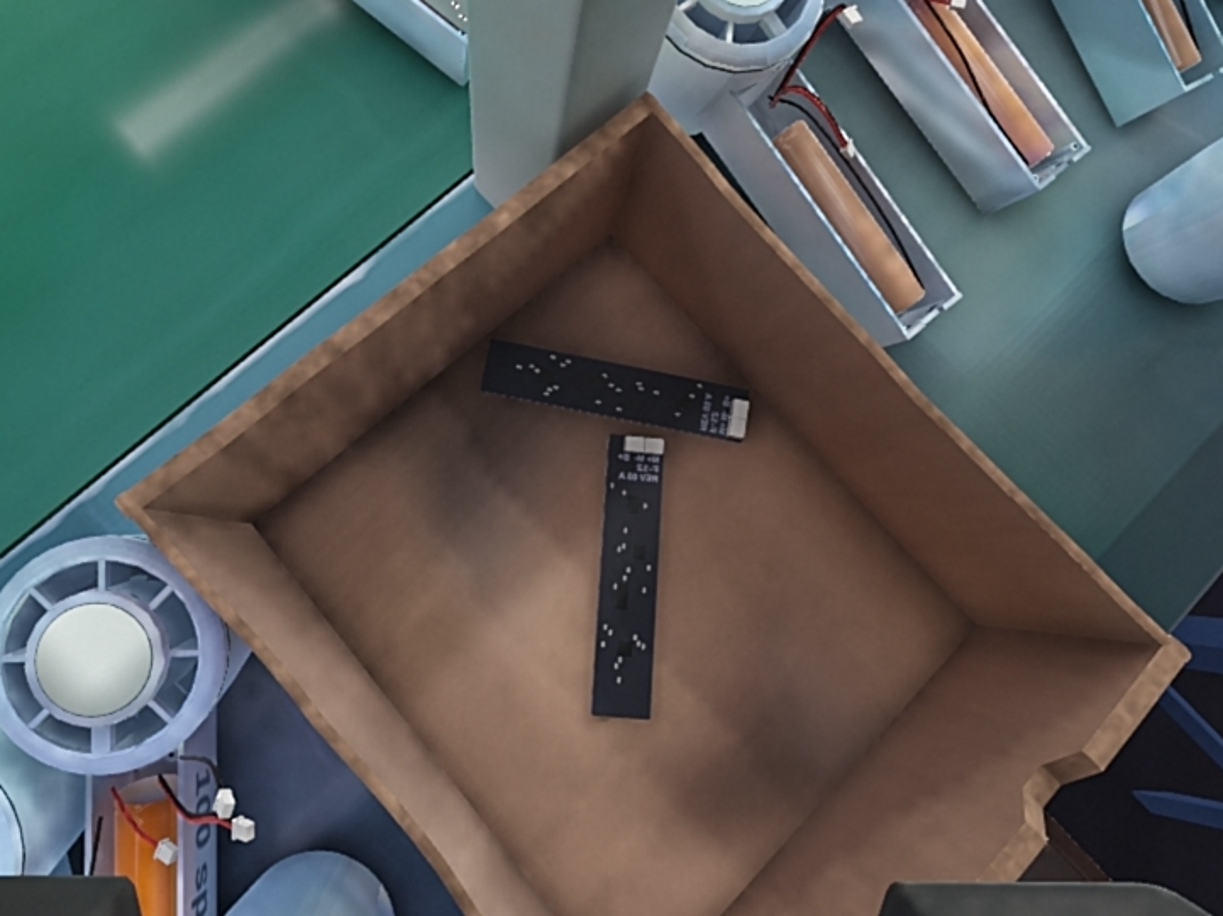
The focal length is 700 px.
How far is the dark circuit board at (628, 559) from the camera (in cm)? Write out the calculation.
Real span ≈ 9.4 cm
Endpoints: (620, 717), (635, 435)
Apparent span = √((635 - 620)² + (717 - 435)²) = 282 px
Distance = focal length · real span / apparent span = 700 · 9.4 / 282 = 23.3 cm
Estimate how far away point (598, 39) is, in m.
0.154
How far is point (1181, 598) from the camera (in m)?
0.248
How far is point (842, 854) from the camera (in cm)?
20.2
